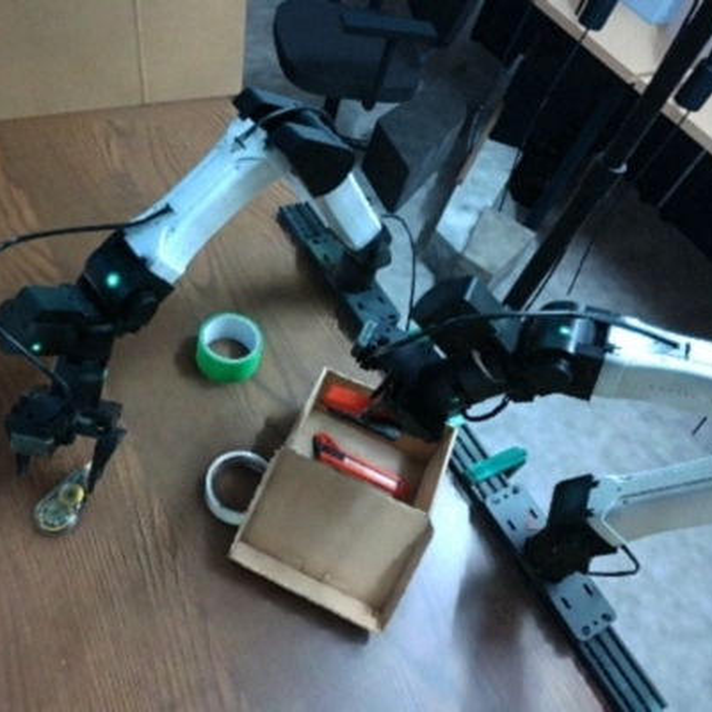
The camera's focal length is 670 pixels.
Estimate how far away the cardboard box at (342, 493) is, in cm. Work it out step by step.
Actual size ≈ 20.6 cm
Edge pixels: (272, 458), (432, 538)
Apparent size = √((432 − 272)² + (538 − 458)²) = 179 px
Depth = focal length × actual size ÷ apparent size = 670 × 20.6 ÷ 179 = 77.1 cm
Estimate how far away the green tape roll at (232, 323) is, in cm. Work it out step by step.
Actual size ≈ 10.2 cm
Edge pixels: (223, 382), (234, 313)
Apparent size = √((234 − 223)² + (382 − 313)²) = 70 px
Depth = focal length × actual size ÷ apparent size = 670 × 10.2 ÷ 70 = 97.6 cm
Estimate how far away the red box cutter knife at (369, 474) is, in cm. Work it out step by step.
Actual size ≈ 14.8 cm
Edge pixels: (311, 439), (406, 496)
Apparent size = √((406 − 311)² + (496 − 439)²) = 111 px
Depth = focal length × actual size ÷ apparent size = 670 × 14.8 ÷ 111 = 89.3 cm
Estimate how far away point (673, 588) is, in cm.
174.6
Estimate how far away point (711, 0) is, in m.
0.51
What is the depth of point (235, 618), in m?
0.77
